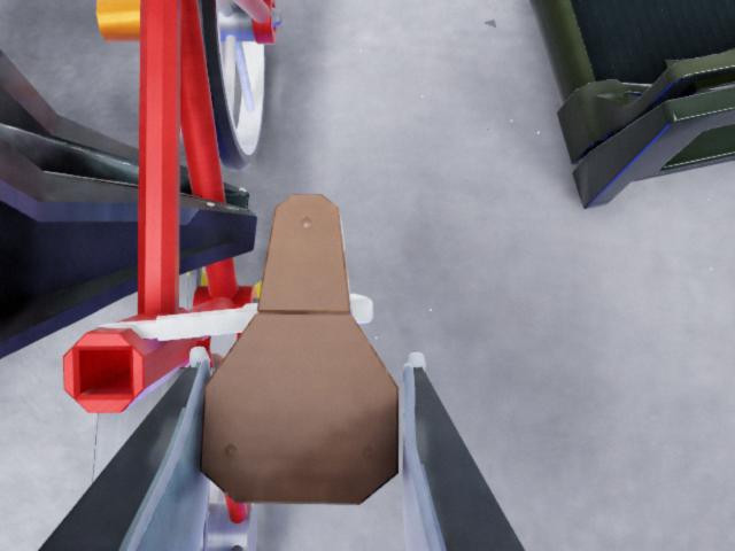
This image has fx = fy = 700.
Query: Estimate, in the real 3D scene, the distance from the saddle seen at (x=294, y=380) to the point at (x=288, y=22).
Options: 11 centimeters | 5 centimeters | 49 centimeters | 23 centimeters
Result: 23 centimeters
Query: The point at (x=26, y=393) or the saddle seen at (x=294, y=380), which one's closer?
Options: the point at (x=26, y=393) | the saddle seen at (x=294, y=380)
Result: the saddle seen at (x=294, y=380)
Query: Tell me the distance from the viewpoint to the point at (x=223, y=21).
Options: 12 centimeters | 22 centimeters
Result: 22 centimeters
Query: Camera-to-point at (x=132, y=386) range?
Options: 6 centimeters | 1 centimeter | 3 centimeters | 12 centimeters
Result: 12 centimeters
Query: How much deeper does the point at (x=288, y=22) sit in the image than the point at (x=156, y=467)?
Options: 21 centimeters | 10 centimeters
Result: 21 centimeters
